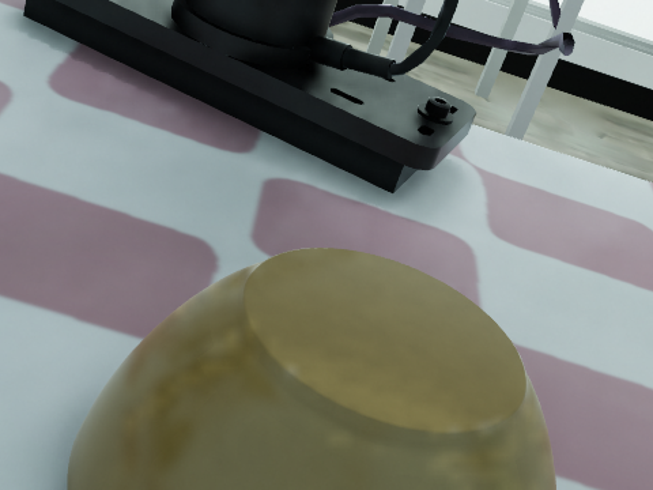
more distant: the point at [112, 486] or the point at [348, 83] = the point at [348, 83]
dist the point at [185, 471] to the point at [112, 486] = 0.021 meters
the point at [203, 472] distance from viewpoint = 0.215 meters
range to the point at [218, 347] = 0.227 meters
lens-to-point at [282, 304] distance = 0.236 meters
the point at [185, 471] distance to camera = 0.217 meters
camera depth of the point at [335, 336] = 0.232 meters
